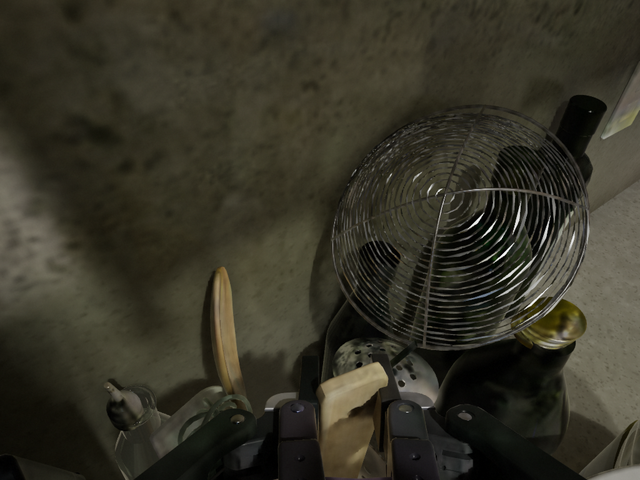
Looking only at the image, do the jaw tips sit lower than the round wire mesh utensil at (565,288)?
yes
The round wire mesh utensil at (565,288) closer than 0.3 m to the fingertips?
yes
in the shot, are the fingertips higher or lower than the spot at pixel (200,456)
higher
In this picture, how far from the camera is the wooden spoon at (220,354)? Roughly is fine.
0.24 m
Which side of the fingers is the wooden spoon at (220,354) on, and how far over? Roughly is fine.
0.06 m left
